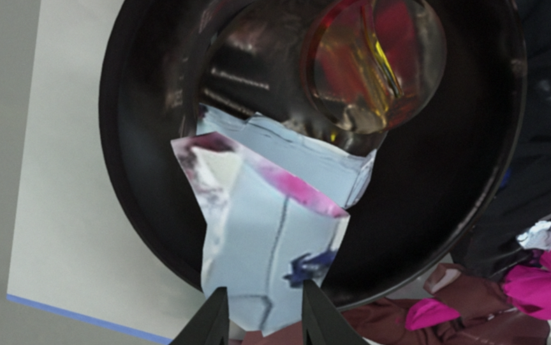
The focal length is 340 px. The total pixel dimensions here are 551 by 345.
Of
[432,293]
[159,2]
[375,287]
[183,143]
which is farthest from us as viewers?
[432,293]

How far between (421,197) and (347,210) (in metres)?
0.046

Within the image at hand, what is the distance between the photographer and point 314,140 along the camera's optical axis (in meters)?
0.176

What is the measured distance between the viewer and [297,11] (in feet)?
0.538

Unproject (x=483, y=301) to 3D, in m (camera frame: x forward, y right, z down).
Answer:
(0.270, 0.161, 0.100)

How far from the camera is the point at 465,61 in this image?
5.63 inches

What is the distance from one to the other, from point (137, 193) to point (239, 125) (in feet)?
0.202

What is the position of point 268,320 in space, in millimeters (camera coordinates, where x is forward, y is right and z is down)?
(112, -2, 49)

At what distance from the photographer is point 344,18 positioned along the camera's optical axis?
0.136 metres

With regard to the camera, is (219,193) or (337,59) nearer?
(219,193)

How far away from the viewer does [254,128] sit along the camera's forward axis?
0.173 meters

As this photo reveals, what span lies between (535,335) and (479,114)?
268mm

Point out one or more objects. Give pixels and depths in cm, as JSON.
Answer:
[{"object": "pink fabric scraps", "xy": [524, 286], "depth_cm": 25.8}, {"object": "light blue scrap", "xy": [249, 240], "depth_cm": 9.9}]

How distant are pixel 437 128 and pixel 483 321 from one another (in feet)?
0.664

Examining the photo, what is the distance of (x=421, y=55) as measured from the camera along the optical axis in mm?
142

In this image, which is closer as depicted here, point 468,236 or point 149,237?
point 149,237

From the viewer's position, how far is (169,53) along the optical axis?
15.3cm

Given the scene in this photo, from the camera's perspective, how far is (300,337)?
0.279 meters
